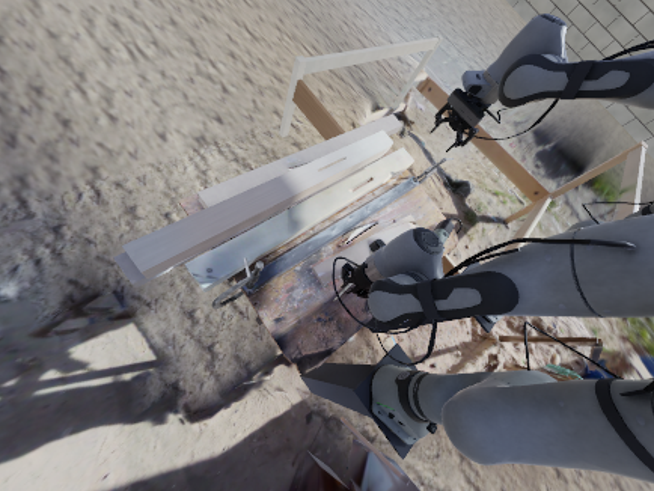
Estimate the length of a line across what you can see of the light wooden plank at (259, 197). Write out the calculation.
Physical size ≈ 9.7 cm
Opposite edges: (254, 186), (267, 216)
Size in pixels = √((267 − 254)² + (216 − 186)²) = 33 px
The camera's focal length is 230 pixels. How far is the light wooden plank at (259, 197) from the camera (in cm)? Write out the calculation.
Distance from the camera = focal length × physical size ÷ size in pixels = 230 × 9.7 ÷ 33 = 67.6 cm
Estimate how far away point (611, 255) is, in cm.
23.7
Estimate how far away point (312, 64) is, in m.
1.597
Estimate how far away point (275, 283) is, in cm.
73.0
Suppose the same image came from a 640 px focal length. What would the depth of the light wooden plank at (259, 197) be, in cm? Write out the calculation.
Distance from the camera = focal length × physical size ÷ size in pixels = 640 × 9.7 ÷ 33 = 188.1 cm
